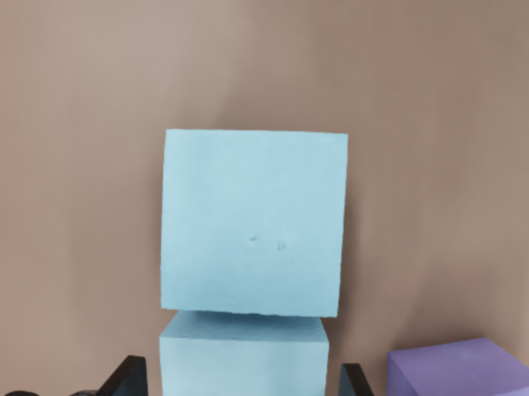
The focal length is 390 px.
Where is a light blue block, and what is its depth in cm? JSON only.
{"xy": [279, 207], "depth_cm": 12.3}
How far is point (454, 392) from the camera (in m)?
0.139
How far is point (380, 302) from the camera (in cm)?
18.7
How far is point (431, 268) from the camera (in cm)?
18.5
